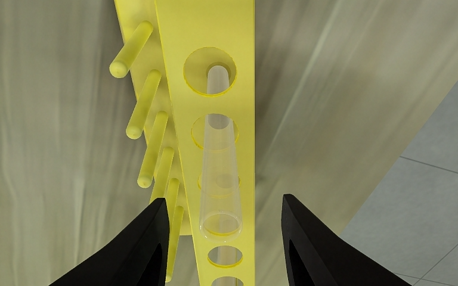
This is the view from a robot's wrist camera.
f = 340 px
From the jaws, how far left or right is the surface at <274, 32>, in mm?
right by 33 millimetres
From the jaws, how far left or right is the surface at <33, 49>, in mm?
left by 128 millimetres
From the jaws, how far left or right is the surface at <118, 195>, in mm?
left by 95 millimetres
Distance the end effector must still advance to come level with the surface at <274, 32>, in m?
approximately 0.141 metres
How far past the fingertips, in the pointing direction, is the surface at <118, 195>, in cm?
approximately 14.9 centimetres
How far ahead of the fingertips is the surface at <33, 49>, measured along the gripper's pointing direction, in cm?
approximately 14.3 centimetres
